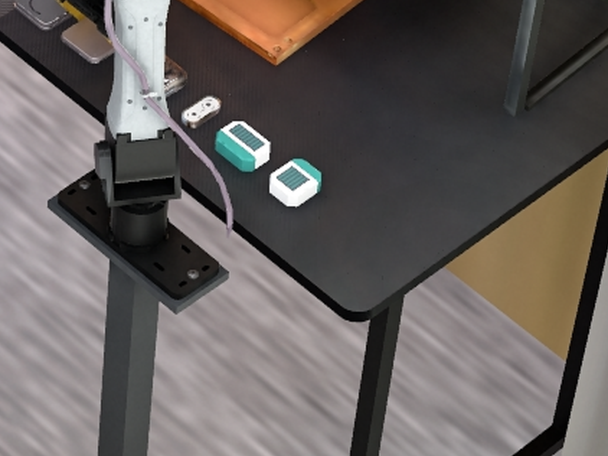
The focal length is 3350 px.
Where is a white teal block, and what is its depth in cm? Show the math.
Position in the image: (247, 150)
Endpoints: (222, 129), (263, 162)
Size in the image = √((263 − 222)² + (162 − 129)²) = 53 px
Actual size ≈ 6.1 cm
Depth = focal length × actual size ÷ size in the image = 3350 × 6.1 ÷ 53 = 385.6 cm
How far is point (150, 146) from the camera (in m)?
3.607
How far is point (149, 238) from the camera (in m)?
3.679
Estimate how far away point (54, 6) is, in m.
3.956
